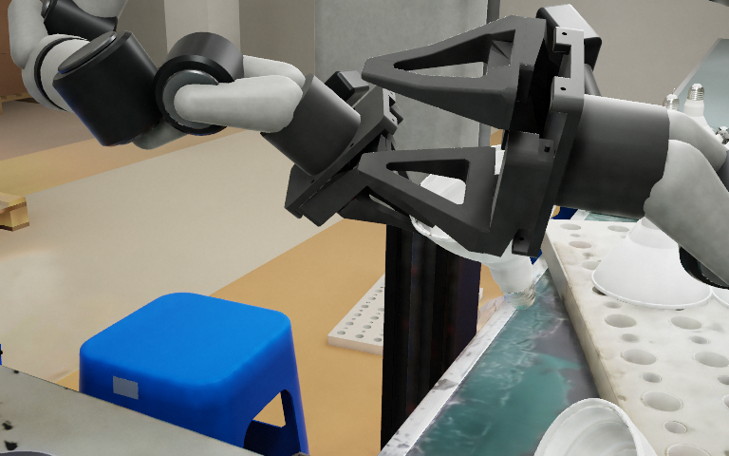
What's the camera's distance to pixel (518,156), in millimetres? 342 millimetres
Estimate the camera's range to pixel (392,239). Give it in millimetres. 935 millimetres
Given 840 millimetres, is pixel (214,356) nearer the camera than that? no
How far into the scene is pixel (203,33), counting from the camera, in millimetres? 512 millimetres
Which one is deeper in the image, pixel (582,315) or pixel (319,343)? pixel (319,343)
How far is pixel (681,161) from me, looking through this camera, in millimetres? 342 millimetres
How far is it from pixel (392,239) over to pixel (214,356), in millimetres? 463 millimetres
